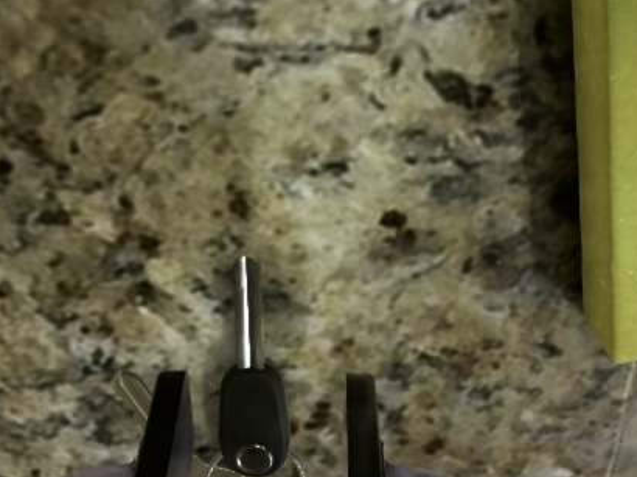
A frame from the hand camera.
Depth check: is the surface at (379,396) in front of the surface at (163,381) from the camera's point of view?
Nope

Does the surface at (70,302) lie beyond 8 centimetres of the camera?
Yep

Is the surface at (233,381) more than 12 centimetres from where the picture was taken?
Yep

